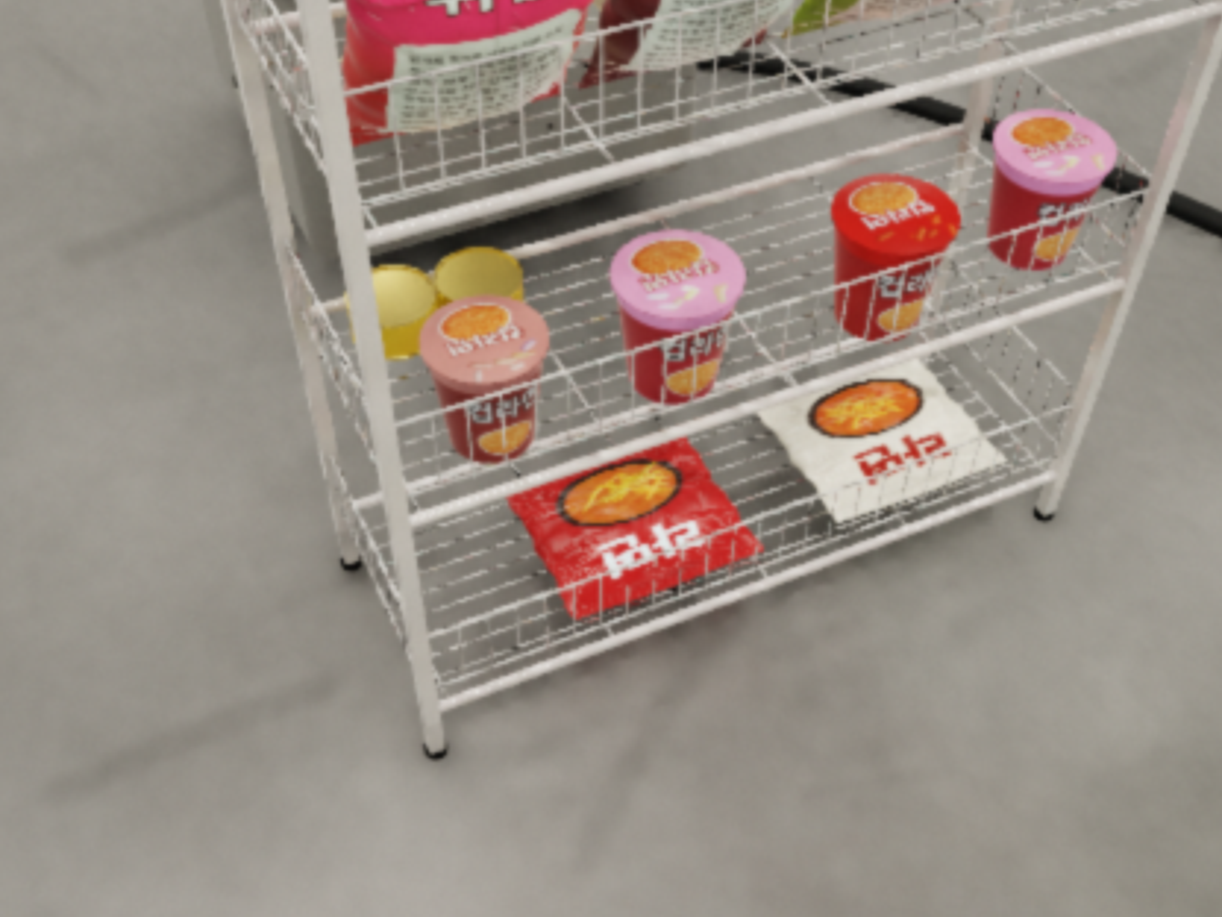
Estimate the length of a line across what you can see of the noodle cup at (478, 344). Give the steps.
Actual size ≈ 9.5 cm
Opposite edges: (426, 361), (546, 324)
Size in the image = √((546 - 426)² + (361 - 324)²) = 126 px
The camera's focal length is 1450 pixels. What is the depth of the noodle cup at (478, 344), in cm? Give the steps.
Distance = focal length · actual size / size in the image = 1450 · 9.5 / 126 = 109.3 cm
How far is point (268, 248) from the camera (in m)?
1.803
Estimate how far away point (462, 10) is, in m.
0.800
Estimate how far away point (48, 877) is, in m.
1.244
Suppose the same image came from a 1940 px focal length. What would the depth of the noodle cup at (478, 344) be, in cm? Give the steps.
Distance = focal length · actual size / size in the image = 1940 · 9.5 / 126 = 146.3 cm
